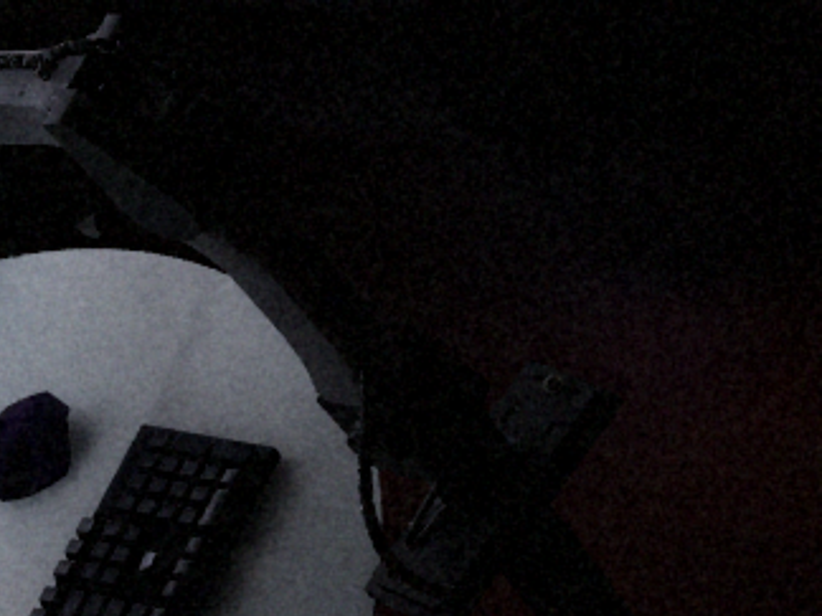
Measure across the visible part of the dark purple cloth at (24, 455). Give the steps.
True size: about 8.1 cm
Opposite edges: (24, 398), (24, 499)
Apparent size = 499 - 398 = 101 px
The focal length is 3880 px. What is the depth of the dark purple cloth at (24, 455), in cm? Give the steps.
Distance from the camera = focal length * true size / apparent size = 3880 * 8.1 / 101 = 311.2 cm
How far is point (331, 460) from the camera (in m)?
2.851
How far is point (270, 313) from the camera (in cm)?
259.2
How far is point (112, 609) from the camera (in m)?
2.834
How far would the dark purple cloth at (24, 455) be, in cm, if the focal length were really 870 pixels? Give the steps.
Distance from the camera = focal length * true size / apparent size = 870 * 8.1 / 101 = 69.8 cm
